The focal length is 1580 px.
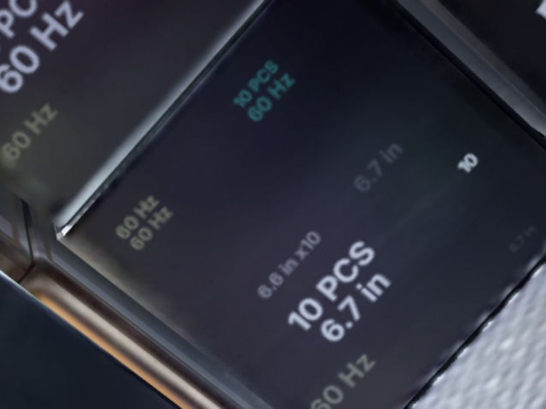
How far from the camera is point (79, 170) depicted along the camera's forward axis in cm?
34.8

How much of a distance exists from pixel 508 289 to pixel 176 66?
0.098 metres

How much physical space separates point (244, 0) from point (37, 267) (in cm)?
7.6

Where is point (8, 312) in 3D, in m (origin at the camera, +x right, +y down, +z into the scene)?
(-0.034, 0.014, 0.207)

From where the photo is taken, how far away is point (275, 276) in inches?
14.36

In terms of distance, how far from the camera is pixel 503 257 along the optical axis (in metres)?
0.375

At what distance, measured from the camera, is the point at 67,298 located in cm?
36.1

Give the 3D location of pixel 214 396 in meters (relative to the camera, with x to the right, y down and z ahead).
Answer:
(-0.014, 0.046, 0.376)

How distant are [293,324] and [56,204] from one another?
6.3 cm

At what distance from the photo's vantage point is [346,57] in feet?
1.158

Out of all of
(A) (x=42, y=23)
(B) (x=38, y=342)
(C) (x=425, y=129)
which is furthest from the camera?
(C) (x=425, y=129)

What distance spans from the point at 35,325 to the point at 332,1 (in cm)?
15.7

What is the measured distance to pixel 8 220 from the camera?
0.372m

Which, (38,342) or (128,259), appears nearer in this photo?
(38,342)

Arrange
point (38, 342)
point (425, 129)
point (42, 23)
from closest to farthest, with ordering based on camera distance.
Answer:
point (38, 342)
point (42, 23)
point (425, 129)

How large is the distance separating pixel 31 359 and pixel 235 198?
164 millimetres

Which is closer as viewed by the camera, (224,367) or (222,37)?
(222,37)

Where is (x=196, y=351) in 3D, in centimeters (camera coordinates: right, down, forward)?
(-1.9, 3.7, 40.1)

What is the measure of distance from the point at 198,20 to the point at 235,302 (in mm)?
67

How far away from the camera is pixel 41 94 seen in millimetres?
341

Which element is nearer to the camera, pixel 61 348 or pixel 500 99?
pixel 61 348

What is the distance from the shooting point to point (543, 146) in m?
0.369

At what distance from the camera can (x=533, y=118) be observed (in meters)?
0.395
